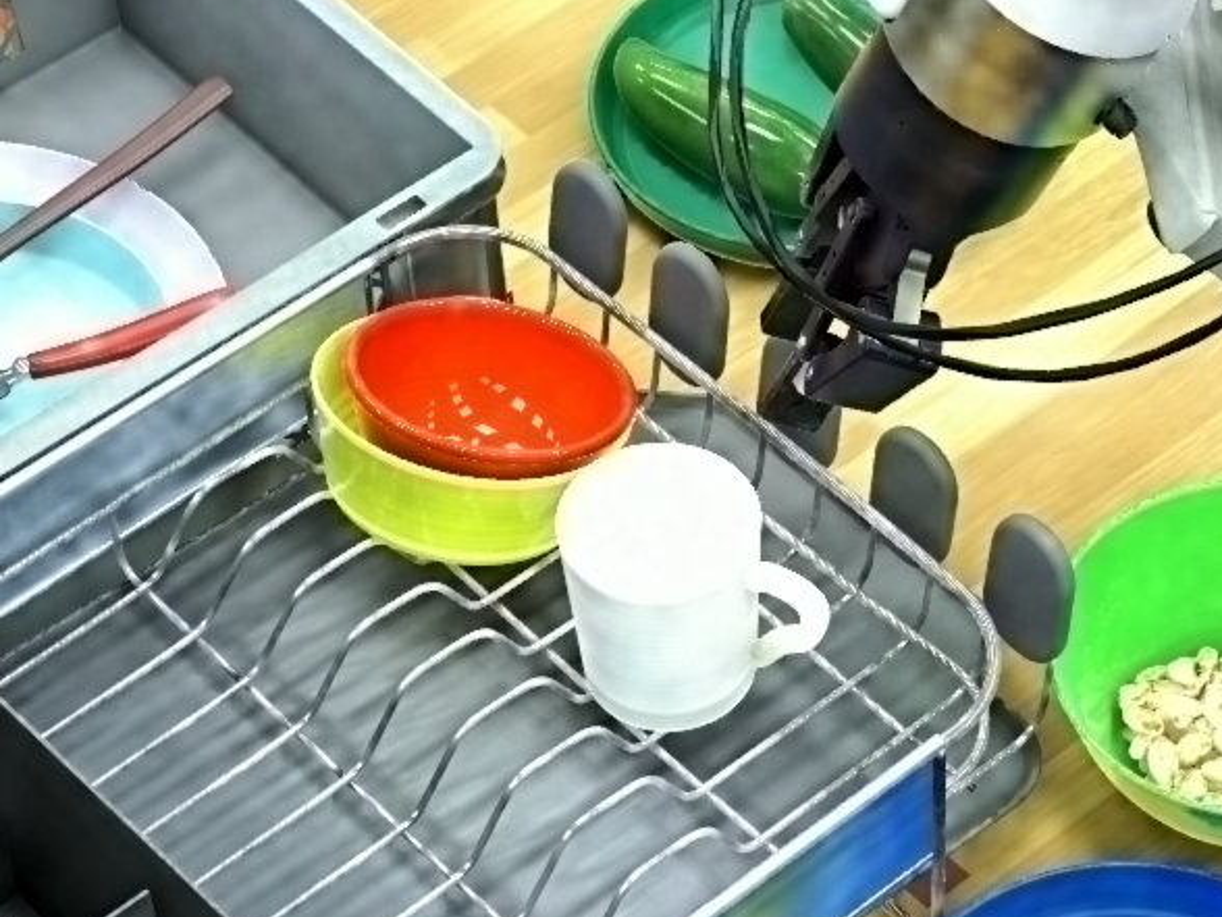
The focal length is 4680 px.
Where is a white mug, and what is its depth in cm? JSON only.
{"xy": [661, 537], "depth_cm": 170.8}
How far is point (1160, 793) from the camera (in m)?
1.651
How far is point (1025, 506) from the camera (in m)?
1.833
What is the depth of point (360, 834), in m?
1.692
